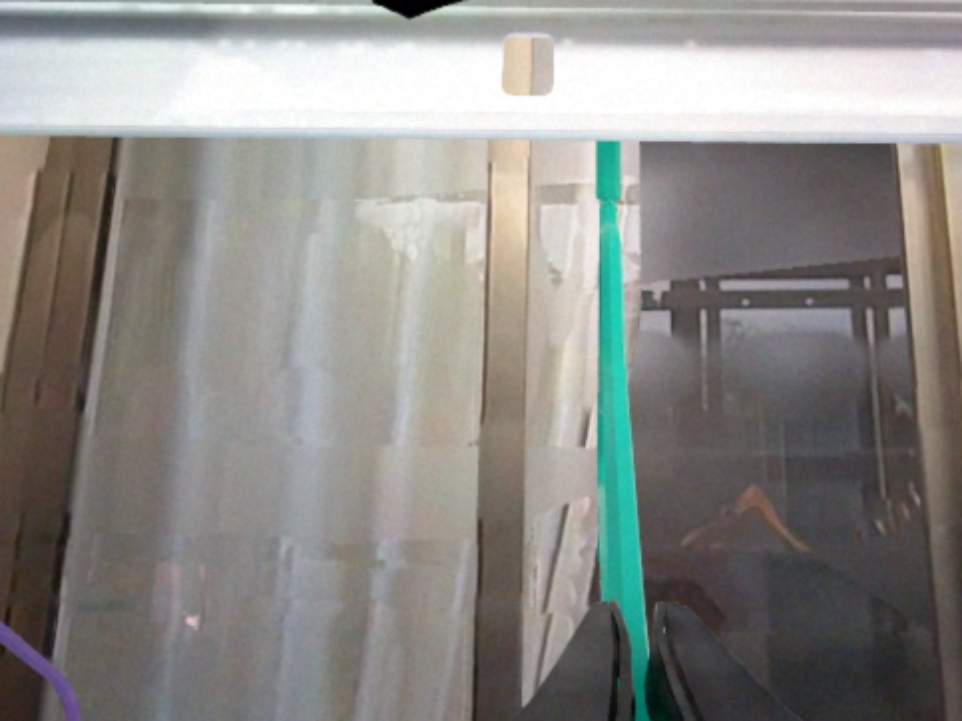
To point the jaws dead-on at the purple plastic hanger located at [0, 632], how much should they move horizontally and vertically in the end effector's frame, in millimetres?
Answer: It's 233 mm left and 132 mm down.
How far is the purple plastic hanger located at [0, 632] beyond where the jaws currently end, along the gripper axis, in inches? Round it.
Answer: 7 in from the fingertips.
